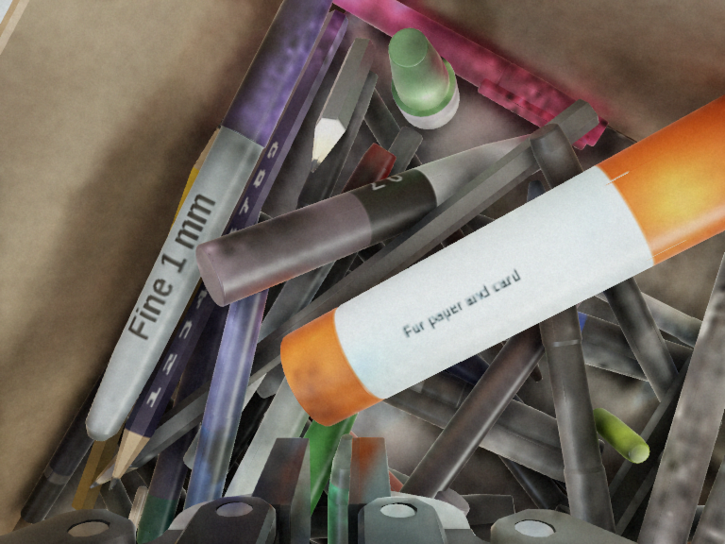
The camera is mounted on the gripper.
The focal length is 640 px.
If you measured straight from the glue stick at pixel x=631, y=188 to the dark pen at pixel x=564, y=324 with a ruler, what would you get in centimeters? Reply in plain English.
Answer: 4 centimeters
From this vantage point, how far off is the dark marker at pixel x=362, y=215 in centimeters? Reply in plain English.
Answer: It's about 14 centimeters away.
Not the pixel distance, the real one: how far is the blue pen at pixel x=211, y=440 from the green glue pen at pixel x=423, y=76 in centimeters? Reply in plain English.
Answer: About 10 centimeters apart.
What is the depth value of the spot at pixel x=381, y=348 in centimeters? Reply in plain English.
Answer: Somewhere near 13 centimeters.
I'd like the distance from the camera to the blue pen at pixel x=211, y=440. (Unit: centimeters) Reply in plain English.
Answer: The blue pen at pixel x=211, y=440 sits about 16 centimeters away.
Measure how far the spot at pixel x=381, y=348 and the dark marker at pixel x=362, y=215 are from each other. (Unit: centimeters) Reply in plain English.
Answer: ~3 centimeters
